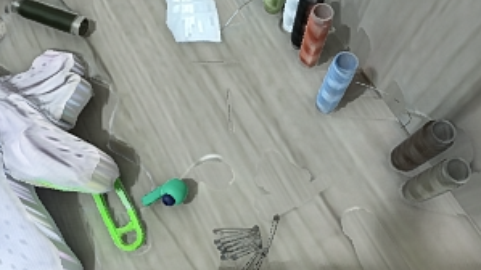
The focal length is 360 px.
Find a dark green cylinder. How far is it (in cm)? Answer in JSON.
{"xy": [71, 21], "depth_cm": 28.3}
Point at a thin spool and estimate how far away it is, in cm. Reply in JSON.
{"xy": [415, 193], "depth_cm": 23.5}
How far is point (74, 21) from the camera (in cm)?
28.3
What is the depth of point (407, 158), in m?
0.235
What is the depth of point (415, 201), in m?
0.242
